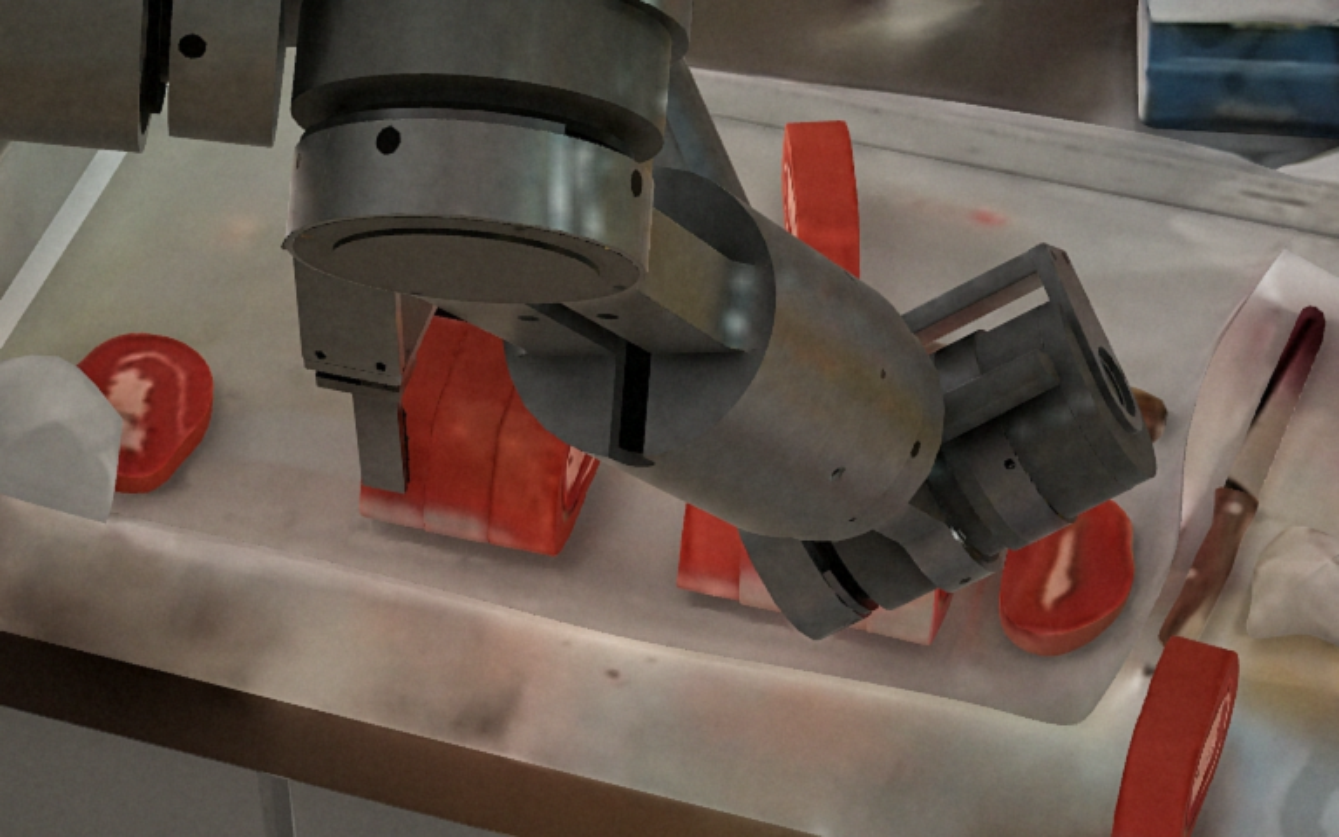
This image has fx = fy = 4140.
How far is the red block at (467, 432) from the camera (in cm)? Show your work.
Real size: about 3.0 cm
Edges: (432, 427), (498, 437)
Size in the image = sqrt((498 - 432)^2 + (437 - 427)^2) = 67 px
Depth = focal length * real size / size in the image = 4140 * 3.0 / 67 = 185.4 cm
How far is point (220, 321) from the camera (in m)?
1.962
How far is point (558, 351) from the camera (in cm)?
134.4
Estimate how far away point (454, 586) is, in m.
1.836
